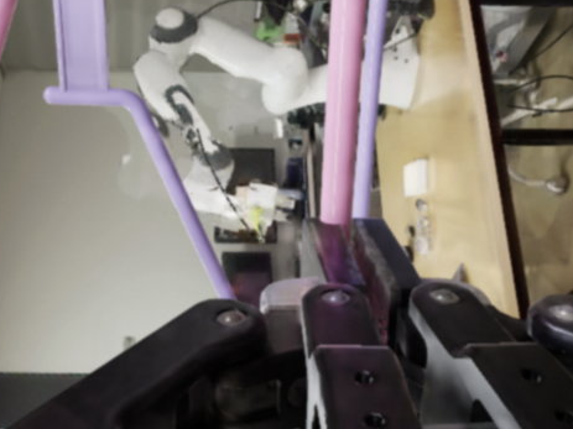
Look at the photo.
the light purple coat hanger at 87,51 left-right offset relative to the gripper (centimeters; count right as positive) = -7.5
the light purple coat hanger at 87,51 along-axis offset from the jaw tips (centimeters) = 13.4
